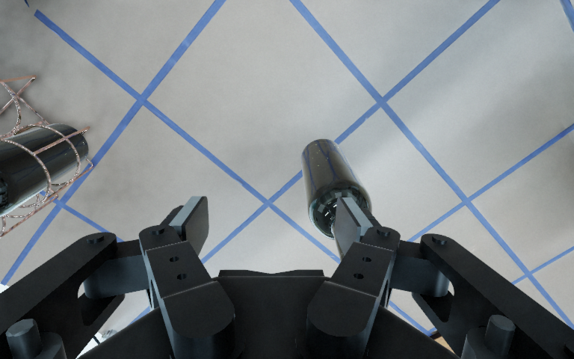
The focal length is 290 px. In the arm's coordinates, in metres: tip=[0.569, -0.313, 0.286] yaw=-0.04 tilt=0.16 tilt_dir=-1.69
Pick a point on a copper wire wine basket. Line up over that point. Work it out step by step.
Copper wire wine basket: at (16, 132)
Spot straight below the gripper: (276, 101)
Error right in the image ≈ -0.331 m
Error up in the image ≈ -0.036 m
Image right, in the arm's axes = (cos(yaw), sin(yaw)) = (cos(-0.04), sin(-0.04)) = (0.999, -0.040)
Image up, in the arm's axes = (-sin(yaw), cos(yaw)) = (0.040, 0.999)
Move = error right * image right + error up * image up = -0.331 * (0.999, -0.040) + (-0.036) * (0.040, 0.999) = (-0.332, -0.023) m
Target = tip + move = (0.569, -0.313) + (-0.332, -0.023) = (0.237, -0.336) m
Length of the move = sqrt((-0.332)^2 + (-0.023)^2) = 0.333 m
Lined up to begin with (within 0.02 m)? 0.333 >= 0.02, so no
